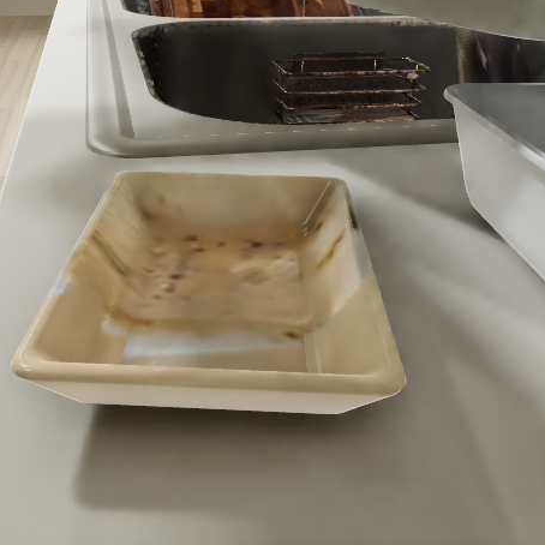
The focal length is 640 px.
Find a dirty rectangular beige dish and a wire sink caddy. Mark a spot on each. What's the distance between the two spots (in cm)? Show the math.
Dirty rectangular beige dish: at (161, 291), depth ≈ 19.3 cm
Wire sink caddy: at (333, 70), depth ≈ 71.3 cm
Gap across the image ≈ 25.8 cm
Depth gap = 71.3 - 19.3 = 52.0 cm
Distance = √(gap across the image² + depth gap²) = √(25.8² + 52.0²) = 58.0 cm
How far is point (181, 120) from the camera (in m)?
0.359
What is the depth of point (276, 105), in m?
0.721
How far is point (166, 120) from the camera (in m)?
0.359
